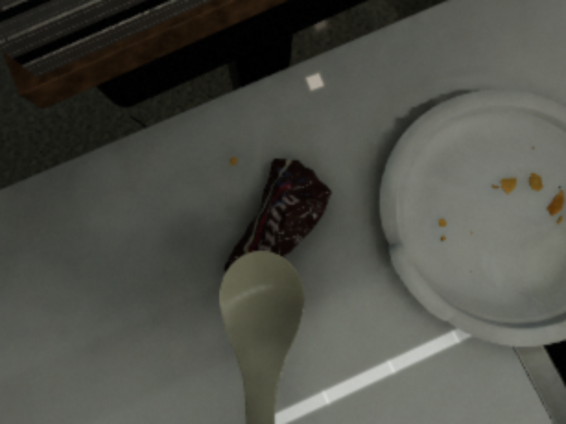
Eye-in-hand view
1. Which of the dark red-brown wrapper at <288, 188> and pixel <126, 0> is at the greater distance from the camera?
Pixel <126, 0>
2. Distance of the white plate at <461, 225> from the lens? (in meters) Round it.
0.19 m
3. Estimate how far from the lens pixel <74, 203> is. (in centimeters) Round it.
18 cm
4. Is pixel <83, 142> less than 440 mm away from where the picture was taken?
No
